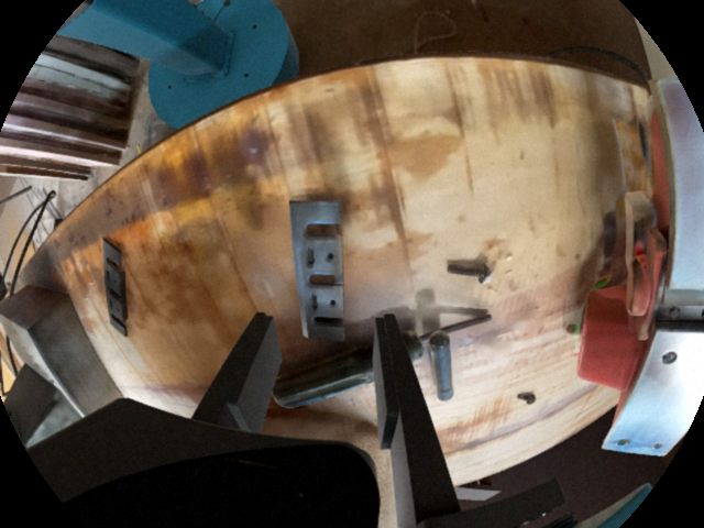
Which one is closer up, the metal socket wrench at pixel x=446, y=388 or the grey slotted planer blade at pixel x=323, y=257?

the grey slotted planer blade

Pixel x=112, y=349 — depth? Use millimeters.

170 millimeters

Tell me which of the dark grey planer blade at pixel x=114, y=301 and pixel x=135, y=341 is more distant from the lens.

pixel x=135, y=341

camera to pixel x=248, y=263 distance pls
Use millimeters.

138 millimeters

What's the depth of pixel x=410, y=334 in this frame? Use millimeters.

143 millimeters

Pick the nearer of pixel x=534, y=207 and pixel x=497, y=289.

pixel x=534, y=207

How far is pixel x=507, y=276 from me, looking through this camera? Use millimeters.

146 millimeters

